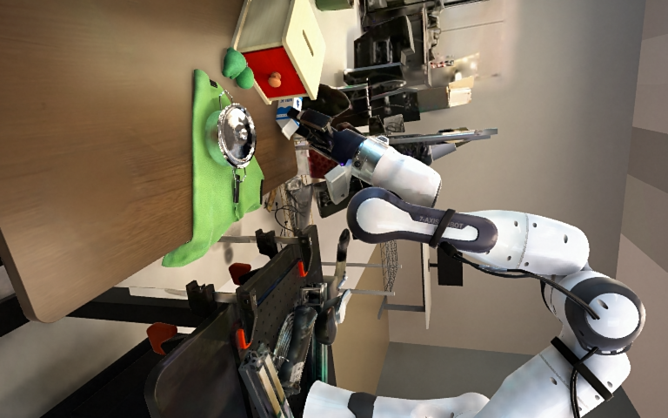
1. How far away from the viewer does the green plush toy seen at x=230, y=68 sit?
606 millimeters from the camera.
2. The pot seen at x=224, y=161 — depth?
The pot seen at x=224, y=161 sits about 571 millimeters away.
3. Which of these two is further from the camera: the spot at pixel x=79, y=346, the spot at pixel x=103, y=276?
The spot at pixel x=79, y=346 is the farther one.
4. Looking at this photo, is the spot at pixel x=430, y=178 or the spot at pixel x=114, y=132 farther from where the picture was taken?
the spot at pixel x=430, y=178
5. Check whether the distance from the camera to the spot at pixel x=46, y=246 is below 150 millimeters.
No.
